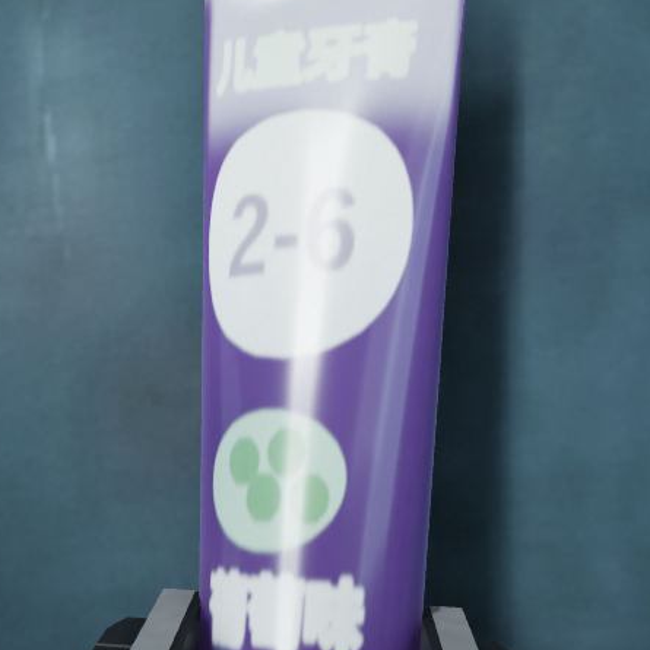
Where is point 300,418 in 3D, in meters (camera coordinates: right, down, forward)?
(-0.004, 0.014, 0.139)

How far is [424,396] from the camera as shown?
14.4cm

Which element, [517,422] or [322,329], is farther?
[517,422]

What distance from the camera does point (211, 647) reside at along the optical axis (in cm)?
13.6

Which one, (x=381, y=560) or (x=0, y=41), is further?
(x=0, y=41)

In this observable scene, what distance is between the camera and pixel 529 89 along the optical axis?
7.38 inches

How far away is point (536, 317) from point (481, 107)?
44 millimetres

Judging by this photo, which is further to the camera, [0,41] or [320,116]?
[0,41]

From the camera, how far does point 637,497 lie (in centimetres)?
17.0

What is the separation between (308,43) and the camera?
0.163 m

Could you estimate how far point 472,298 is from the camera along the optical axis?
18.3cm

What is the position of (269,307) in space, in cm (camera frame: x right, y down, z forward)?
(-0.9, -0.3, 14.7)

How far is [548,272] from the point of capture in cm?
18.1

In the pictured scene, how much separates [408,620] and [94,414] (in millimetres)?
91

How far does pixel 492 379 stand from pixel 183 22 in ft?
0.340

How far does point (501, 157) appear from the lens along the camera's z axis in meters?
0.187

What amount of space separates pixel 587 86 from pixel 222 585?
116 mm
